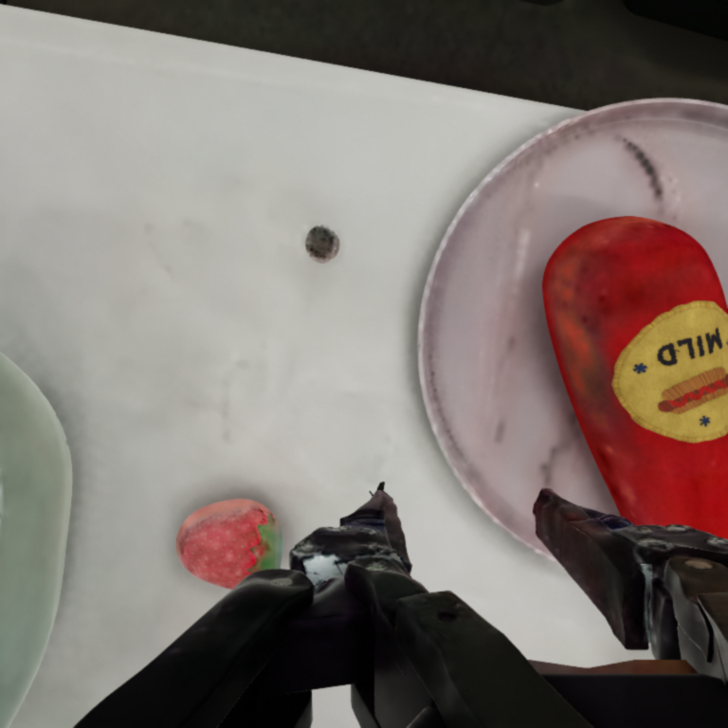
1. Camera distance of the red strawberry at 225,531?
around 28.4 centimetres
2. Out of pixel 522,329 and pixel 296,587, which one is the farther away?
pixel 522,329
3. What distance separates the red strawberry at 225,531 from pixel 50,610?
around 10.1 centimetres
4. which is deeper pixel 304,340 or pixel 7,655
pixel 304,340
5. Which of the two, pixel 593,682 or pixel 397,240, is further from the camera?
pixel 397,240
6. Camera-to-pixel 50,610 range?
around 28.2 centimetres
